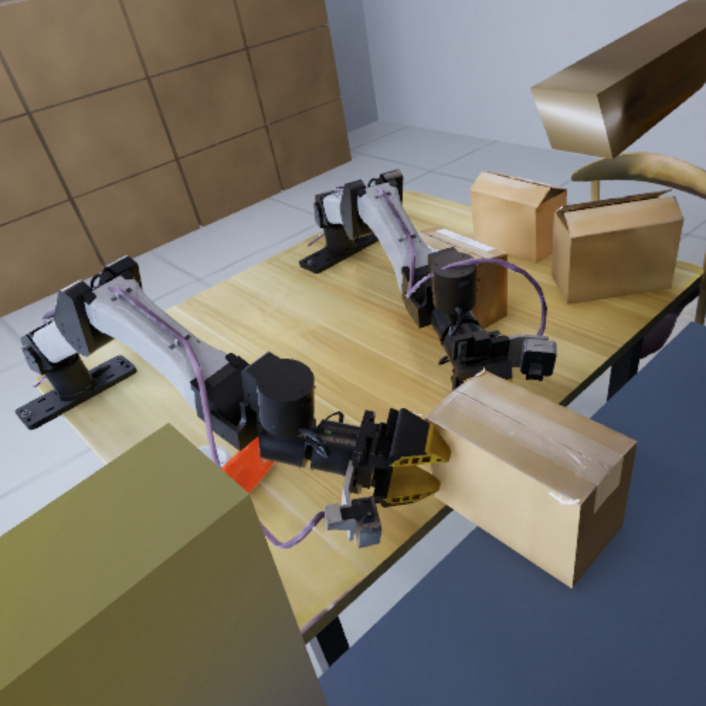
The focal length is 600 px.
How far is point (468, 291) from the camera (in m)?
0.758
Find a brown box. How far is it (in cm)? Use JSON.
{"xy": [552, 495], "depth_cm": 53.4}
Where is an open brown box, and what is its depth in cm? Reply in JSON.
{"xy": [621, 265], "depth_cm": 103.9}
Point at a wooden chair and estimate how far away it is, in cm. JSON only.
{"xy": [705, 182], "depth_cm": 148.0}
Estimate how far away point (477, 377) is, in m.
0.675
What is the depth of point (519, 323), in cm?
105.4
